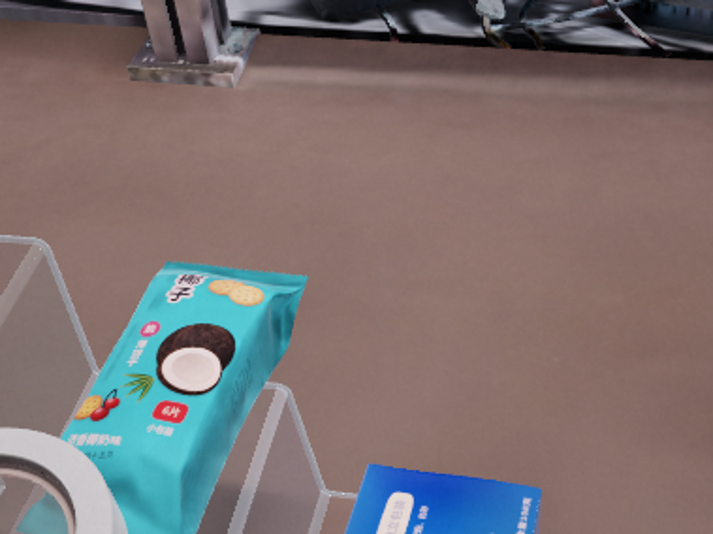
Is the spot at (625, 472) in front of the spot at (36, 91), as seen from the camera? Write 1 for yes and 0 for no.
1
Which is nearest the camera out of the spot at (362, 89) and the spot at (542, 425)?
spot at (542, 425)
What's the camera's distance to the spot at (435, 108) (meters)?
0.695
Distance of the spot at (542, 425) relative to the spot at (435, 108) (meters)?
0.255
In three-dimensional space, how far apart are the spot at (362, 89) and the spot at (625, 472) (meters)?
0.327
